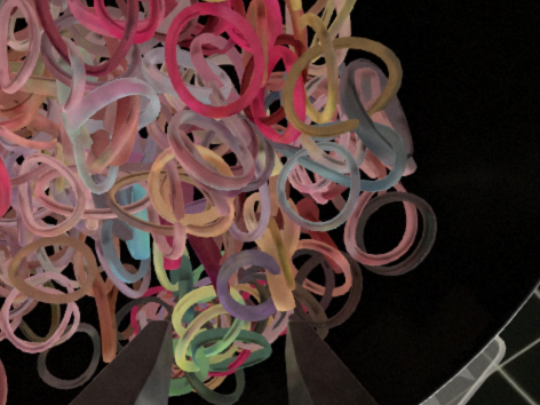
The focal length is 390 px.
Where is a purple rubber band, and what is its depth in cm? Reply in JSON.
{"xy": [256, 254], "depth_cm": 9.6}
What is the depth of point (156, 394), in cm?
7.0
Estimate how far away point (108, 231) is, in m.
0.109
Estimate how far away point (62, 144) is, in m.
0.100
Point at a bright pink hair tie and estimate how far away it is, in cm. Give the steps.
Pixel: (169, 52)
Edges: (169, 77), (259, 41)
Span in the image = sqrt((259 - 169)**2 + (77 - 41)**2) = 97 px
True span ~ 1.9 cm
Depth = focal length * true span / span in the image = 390 * 1.9 / 97 = 7.6 cm
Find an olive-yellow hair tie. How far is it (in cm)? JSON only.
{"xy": [309, 54], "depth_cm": 7.6}
